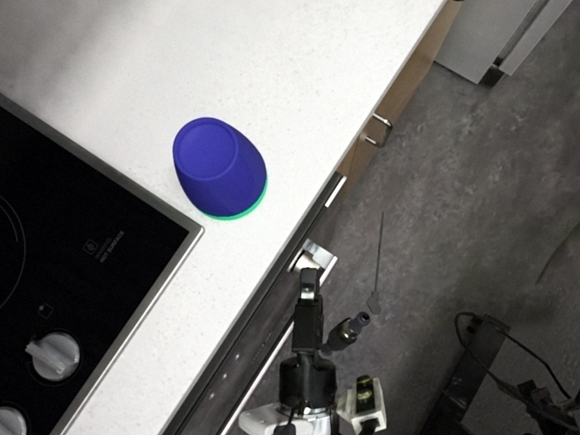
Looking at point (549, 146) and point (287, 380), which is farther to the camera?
point (549, 146)

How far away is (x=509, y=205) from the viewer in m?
1.319

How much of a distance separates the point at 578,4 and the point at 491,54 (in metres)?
0.444

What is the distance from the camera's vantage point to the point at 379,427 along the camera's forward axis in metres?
0.551

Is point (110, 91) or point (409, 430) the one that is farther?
point (409, 430)

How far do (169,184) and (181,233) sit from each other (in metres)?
0.052

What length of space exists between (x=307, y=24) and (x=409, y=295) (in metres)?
0.947

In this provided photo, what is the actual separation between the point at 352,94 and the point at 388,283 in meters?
0.901

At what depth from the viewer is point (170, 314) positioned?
1.461ft

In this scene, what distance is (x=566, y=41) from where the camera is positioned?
1393 millimetres

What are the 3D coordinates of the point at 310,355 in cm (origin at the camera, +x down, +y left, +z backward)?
(17.1, -2.5, -59.9)

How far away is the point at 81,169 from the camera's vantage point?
1.531ft

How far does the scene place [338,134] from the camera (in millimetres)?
467

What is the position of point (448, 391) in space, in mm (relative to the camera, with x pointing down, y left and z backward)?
(428, -390, -1176)

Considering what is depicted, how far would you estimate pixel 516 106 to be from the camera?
136.6cm

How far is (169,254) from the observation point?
1.470 ft

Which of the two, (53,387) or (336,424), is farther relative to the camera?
(336,424)
